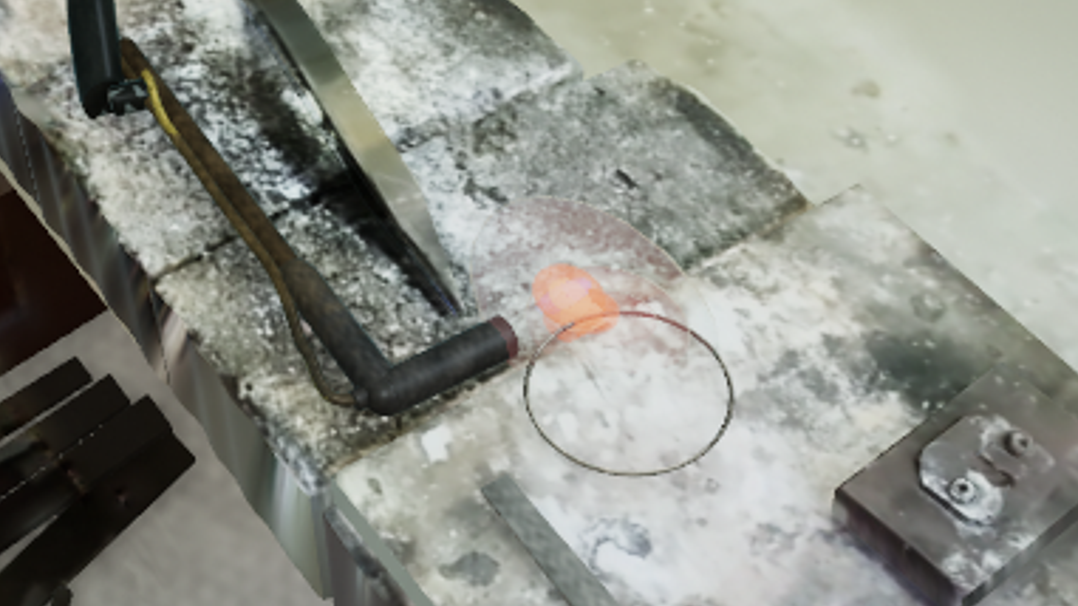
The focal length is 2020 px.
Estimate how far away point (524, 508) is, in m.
0.581
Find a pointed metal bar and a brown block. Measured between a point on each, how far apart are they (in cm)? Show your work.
Pointed metal bar: pixel (357, 145), depth: about 68.3 cm
Brown block: pixel (960, 488), depth: about 55.5 cm
Difference across the image: about 18.7 cm
Depth difference = 68.3 - 55.5 = 12.8 cm
Total distance = sqrt(difference across the image^2 + depth difference^2) = sqrt(18.7^2 + 12.8^2) = 22.7 cm
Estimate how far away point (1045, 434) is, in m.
0.570
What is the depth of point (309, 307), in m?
0.635
